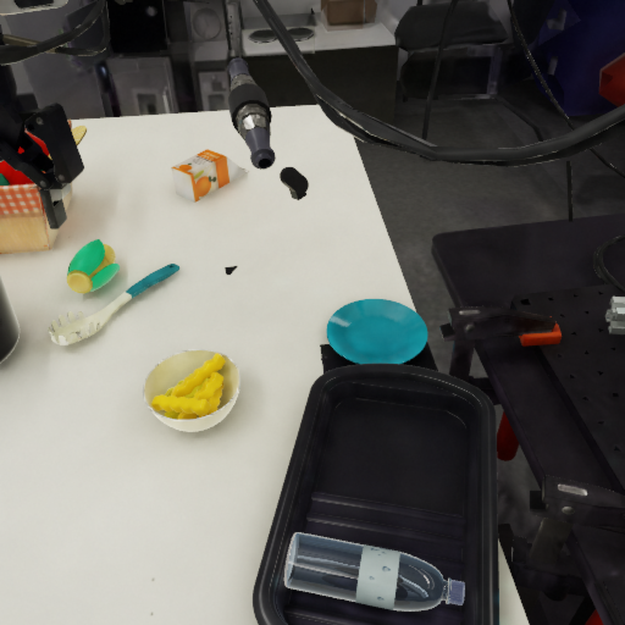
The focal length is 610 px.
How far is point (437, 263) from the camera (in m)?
0.695
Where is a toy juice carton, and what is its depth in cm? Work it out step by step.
Position in the image: (209, 164)
Opposite edges: (175, 189), (229, 158)
Apparent size = √((229 − 175)² + (189 − 158)²) = 62 px
Physical size ≈ 8.5 cm
Distance = focal length × physical size ÷ apparent size = 610 × 8.5 ÷ 62 = 83.6 cm
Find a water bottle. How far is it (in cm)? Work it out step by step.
Position in the image: (370, 584)
Opposite edges: (286, 558), (465, 594)
Apparent size = √((465 − 286)² + (594 − 558)²) = 183 px
Physical size ≈ 11.6 cm
Distance = focal length × physical size ÷ apparent size = 610 × 11.6 ÷ 183 = 38.7 cm
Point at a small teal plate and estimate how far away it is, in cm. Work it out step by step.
Position in the image: (358, 341)
Opposite edges: (326, 331), (426, 331)
Apparent size = 426 − 326 = 100 px
Physical size ≈ 10.0 cm
Distance = focal length × physical size ÷ apparent size = 610 × 10.0 ÷ 100 = 61.0 cm
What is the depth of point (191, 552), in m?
0.443
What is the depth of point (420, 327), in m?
0.609
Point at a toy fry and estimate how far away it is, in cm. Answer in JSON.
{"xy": [162, 401], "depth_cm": 51.2}
